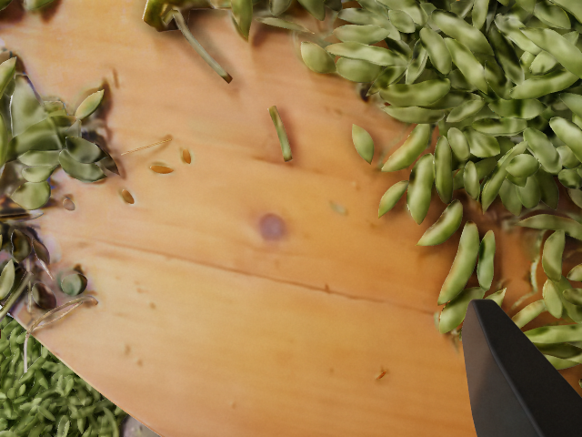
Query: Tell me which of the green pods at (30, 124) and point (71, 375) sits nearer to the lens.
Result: Looks like the green pods at (30, 124).
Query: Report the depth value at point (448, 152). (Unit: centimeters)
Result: That's 38.2 centimetres.
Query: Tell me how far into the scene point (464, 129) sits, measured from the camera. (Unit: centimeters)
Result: Looks like 38.6 centimetres.
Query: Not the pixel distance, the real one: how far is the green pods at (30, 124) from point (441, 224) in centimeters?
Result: Somewhere around 24.8 centimetres.
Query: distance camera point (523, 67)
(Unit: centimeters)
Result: Its depth is about 37.1 centimetres.
